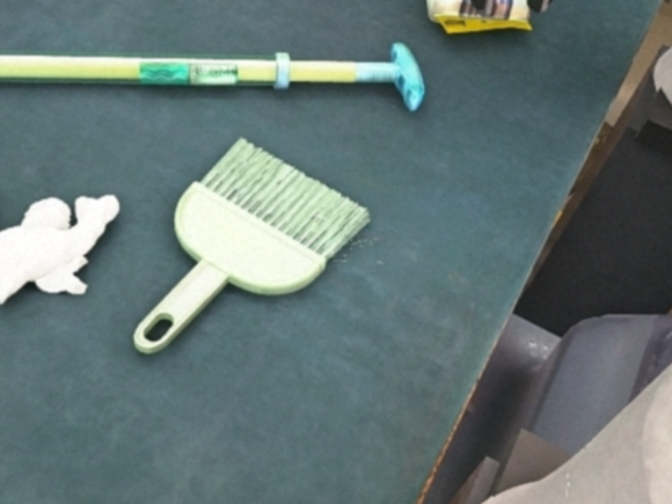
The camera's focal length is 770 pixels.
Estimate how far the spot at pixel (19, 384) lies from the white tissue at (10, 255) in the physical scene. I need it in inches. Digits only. 3.4
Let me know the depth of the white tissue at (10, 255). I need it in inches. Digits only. 20.2
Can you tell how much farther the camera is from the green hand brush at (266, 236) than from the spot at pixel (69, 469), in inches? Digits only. 3.9
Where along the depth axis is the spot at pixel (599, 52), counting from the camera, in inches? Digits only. 30.0
